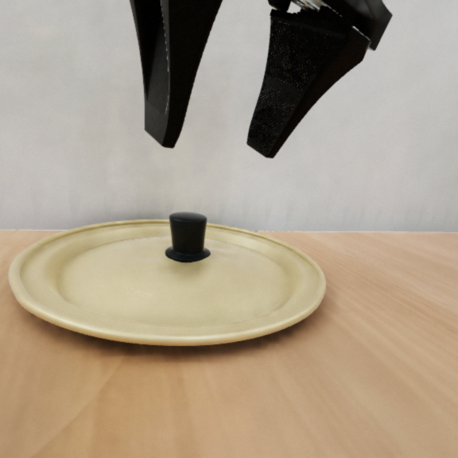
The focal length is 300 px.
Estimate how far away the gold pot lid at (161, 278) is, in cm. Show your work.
Actual span ≈ 15.6 cm
Opposite edges: (8, 278), (325, 278)
Span in pixels = 325 - 8 = 317 px
Depth = focal length * actual span / span in pixels = 300 * 15.6 / 317 = 14.8 cm
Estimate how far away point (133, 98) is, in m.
0.23
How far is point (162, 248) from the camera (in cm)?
18.3
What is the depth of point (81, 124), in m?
0.22
